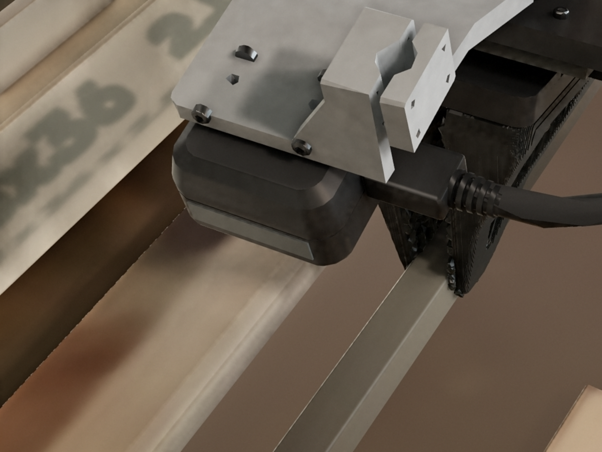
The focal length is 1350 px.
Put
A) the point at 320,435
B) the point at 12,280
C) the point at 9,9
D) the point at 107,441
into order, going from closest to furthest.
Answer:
the point at 320,435 → the point at 107,441 → the point at 12,280 → the point at 9,9

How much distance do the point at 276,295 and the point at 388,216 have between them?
0.185 feet

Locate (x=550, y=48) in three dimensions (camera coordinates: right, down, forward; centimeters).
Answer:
(5.5, -3.9, 30.1)

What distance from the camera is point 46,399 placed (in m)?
0.380

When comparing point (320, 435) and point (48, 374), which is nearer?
point (320, 435)

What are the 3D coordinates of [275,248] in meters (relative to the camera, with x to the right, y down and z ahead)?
(-0.005, 0.005, 0.294)

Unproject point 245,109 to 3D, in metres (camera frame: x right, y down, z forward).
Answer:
(-0.011, -0.024, 0.281)

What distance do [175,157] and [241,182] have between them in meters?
0.017

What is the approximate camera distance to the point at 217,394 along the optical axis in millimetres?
395

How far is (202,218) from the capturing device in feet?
0.977

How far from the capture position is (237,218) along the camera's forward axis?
0.290 meters

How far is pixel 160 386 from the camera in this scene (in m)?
0.381

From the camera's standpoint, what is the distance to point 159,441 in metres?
0.372

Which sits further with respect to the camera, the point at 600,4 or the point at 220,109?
the point at 600,4

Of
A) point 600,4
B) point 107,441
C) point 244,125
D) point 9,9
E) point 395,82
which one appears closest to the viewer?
point 395,82

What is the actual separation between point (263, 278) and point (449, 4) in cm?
14.3

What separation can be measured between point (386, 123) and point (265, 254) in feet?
0.558

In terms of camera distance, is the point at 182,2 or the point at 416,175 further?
the point at 182,2

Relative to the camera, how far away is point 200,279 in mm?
411

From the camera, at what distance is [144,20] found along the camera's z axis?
454 millimetres

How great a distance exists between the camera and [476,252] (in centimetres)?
36.5

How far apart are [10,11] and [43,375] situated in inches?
5.22

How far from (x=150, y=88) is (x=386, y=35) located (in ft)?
0.713
